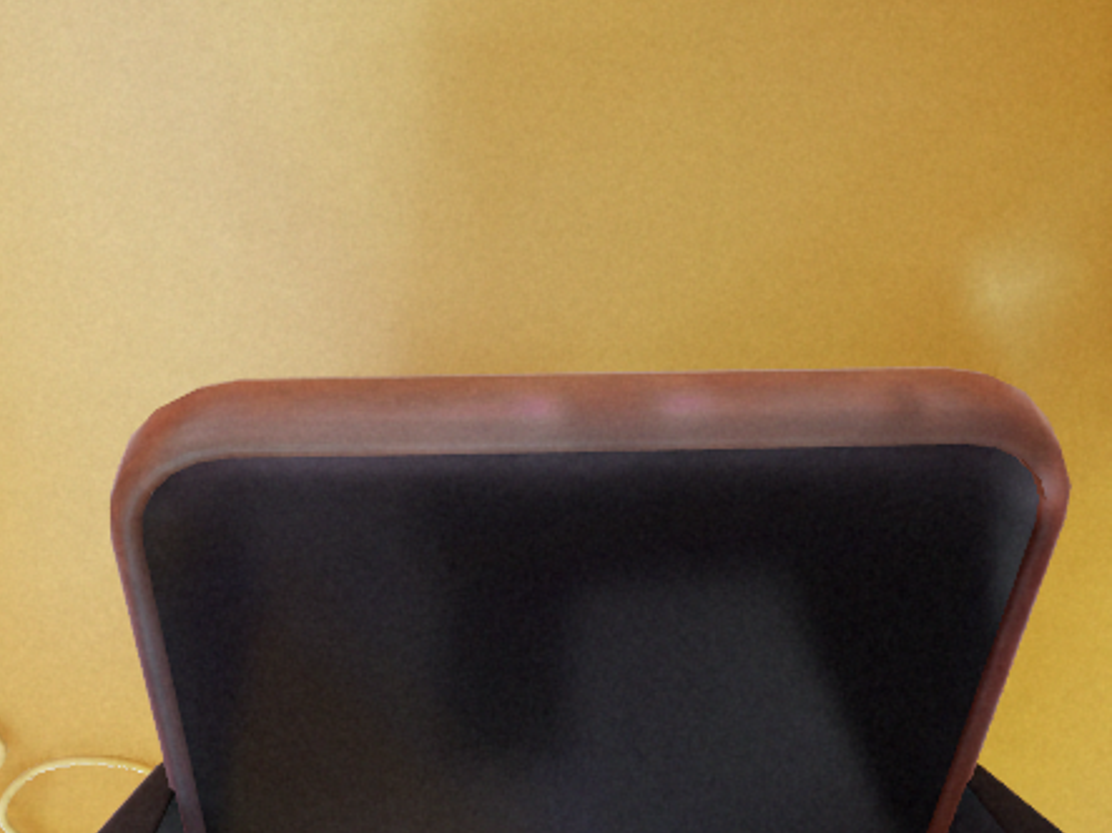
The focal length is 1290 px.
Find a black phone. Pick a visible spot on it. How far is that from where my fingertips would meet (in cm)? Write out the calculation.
Where the fingertips would meet: at (564, 801), depth ≈ 13.6 cm
Black phone: at (498, 816), depth ≈ 12.8 cm
Ahead = object depth - fingertip depth = 12.8 - 13.6 = -0.8 cm
Right of the fingertips ≈ -0.7 cm
Down from the fingertips ≈ 0.0 cm
Total distance = √(ahead² + right² + down²) = √((-0.8)² + (-0.7)² + 0.0²) = 1.1 cm
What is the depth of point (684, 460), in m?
0.099
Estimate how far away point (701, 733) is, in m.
0.120
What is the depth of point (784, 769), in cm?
12.4
